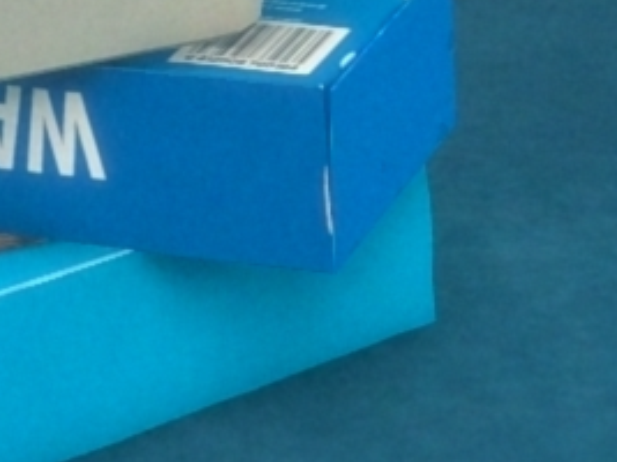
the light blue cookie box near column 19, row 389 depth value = 54.7 centimetres
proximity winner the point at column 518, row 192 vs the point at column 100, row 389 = the point at column 100, row 389
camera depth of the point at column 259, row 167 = 52.7 centimetres
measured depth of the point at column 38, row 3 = 51.0 centimetres
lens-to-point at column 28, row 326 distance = 54.2 centimetres
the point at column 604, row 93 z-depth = 75.0 centimetres
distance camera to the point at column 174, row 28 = 52.8 centimetres
